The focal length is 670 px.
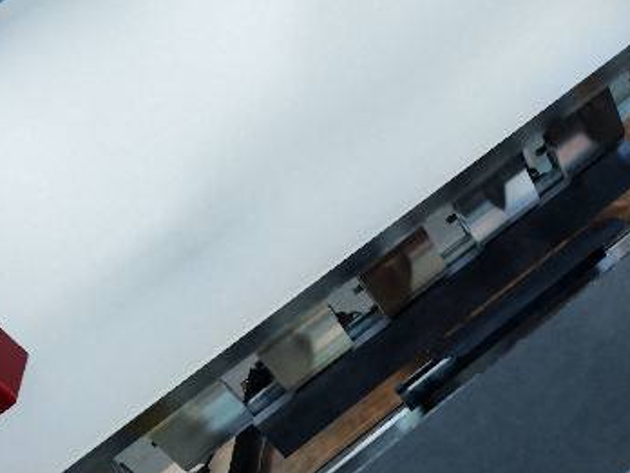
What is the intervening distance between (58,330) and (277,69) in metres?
0.498

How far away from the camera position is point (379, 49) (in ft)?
3.515

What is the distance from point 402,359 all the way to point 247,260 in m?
0.362

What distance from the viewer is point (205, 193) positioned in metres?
1.050

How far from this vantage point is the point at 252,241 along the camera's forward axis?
3.558 feet

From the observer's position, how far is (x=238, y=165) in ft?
3.458

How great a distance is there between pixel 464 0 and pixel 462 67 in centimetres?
9.9

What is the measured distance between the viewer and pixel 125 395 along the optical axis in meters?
1.085

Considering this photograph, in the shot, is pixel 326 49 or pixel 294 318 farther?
pixel 294 318

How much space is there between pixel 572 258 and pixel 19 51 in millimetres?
985

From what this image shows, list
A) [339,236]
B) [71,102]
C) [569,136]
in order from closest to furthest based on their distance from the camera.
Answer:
[71,102], [339,236], [569,136]

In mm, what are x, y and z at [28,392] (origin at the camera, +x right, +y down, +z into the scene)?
(-417, 234, 1046)

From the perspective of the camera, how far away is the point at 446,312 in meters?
1.241

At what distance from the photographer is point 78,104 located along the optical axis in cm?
98.4

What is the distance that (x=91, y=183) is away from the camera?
3.308 ft

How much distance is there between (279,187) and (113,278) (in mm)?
280

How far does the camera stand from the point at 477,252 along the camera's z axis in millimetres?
1232

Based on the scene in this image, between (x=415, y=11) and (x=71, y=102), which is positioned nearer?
(x=71, y=102)

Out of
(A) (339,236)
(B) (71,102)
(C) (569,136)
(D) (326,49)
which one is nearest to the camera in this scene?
(B) (71,102)

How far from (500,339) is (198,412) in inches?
23.11

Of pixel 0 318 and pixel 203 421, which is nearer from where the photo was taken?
pixel 0 318

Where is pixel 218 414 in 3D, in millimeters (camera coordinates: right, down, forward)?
(-162, 304, 1154)

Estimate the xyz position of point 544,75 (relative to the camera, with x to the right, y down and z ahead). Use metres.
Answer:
(0.397, -0.277, 1.153)
